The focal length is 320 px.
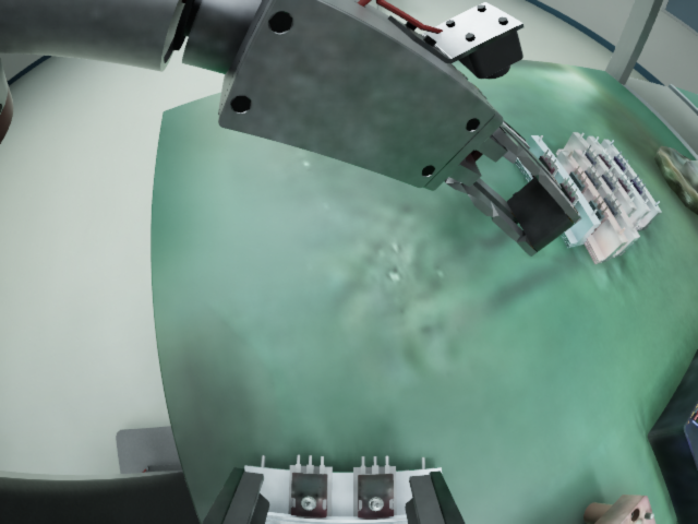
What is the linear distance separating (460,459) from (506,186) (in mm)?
197

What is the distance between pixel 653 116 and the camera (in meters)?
0.349

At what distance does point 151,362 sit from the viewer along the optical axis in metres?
0.858

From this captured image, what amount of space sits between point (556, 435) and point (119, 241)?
1.449 metres

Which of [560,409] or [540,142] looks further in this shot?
[540,142]

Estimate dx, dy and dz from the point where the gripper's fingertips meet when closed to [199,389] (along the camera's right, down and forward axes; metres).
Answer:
(-0.077, -0.018, 0.049)

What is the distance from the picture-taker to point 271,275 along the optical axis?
0.616 feet

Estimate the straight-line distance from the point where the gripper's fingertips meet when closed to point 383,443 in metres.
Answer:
0.043

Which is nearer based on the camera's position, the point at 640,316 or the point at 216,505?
the point at 216,505

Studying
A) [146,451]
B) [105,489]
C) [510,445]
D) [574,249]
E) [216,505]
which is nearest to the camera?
[216,505]

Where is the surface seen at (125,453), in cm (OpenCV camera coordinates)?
(-65.3, 56.1, 66.0)

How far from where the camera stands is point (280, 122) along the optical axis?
78 millimetres

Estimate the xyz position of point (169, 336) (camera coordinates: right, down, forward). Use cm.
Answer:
(-10.7, 4.4, 16.7)

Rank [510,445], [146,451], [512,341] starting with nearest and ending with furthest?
[510,445] < [512,341] < [146,451]

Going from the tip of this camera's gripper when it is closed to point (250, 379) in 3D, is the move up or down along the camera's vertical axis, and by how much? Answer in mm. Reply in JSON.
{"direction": "up", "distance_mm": 25}

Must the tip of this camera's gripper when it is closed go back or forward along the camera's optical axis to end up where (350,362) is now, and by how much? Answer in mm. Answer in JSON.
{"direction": "forward", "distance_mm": 59}

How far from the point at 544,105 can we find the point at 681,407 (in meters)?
0.343

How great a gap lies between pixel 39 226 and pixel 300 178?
74.42 inches

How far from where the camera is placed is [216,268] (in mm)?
190

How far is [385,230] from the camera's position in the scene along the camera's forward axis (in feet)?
0.671

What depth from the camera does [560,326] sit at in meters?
0.169

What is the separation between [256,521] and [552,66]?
0.624 meters

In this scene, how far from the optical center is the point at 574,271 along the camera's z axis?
0.190 m

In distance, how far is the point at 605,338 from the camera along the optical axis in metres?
0.163

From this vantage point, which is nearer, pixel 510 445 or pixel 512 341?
pixel 510 445

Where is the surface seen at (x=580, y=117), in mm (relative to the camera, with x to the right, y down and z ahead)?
(290, -181, 299)

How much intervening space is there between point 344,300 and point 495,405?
10.4 centimetres
